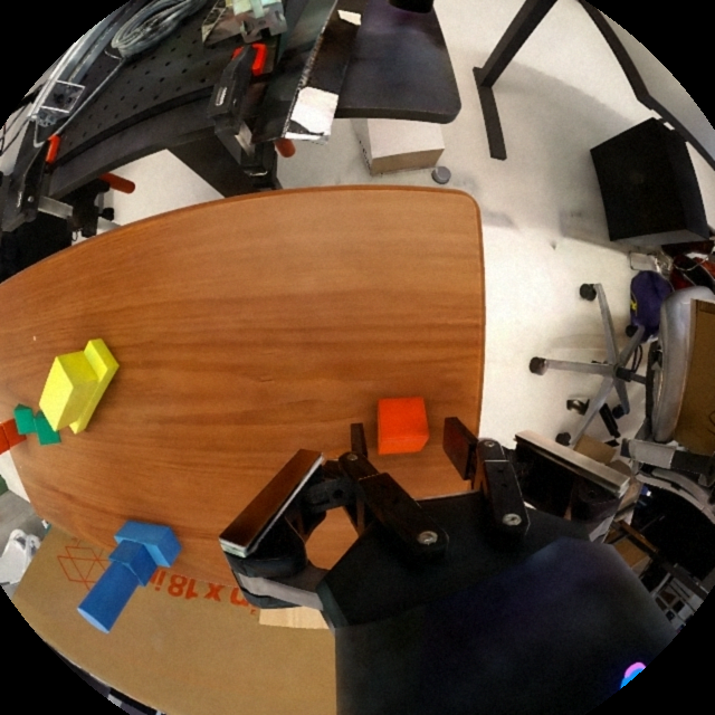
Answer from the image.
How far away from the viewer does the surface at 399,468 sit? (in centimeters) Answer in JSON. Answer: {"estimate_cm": 19.1}
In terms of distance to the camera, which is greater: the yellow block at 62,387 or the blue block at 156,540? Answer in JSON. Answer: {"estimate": "blue block"}
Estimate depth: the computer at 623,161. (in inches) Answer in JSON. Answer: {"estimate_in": 25.2}
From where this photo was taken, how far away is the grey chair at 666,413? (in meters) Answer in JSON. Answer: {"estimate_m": 0.435}
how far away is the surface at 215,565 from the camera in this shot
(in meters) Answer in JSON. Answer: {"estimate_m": 0.206}
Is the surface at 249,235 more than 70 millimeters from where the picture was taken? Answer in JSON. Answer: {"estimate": true}
